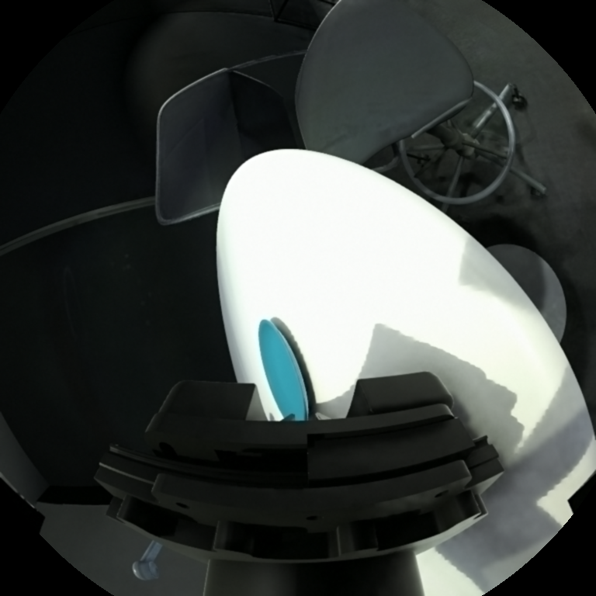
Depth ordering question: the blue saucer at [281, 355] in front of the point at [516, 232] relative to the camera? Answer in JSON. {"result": true}
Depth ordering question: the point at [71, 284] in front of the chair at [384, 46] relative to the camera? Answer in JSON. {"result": false}
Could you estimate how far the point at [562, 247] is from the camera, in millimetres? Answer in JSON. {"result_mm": 497}
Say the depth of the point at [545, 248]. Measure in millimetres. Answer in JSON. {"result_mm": 567}
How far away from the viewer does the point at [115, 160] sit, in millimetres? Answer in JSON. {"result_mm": 758}
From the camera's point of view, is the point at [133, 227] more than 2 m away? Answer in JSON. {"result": false}
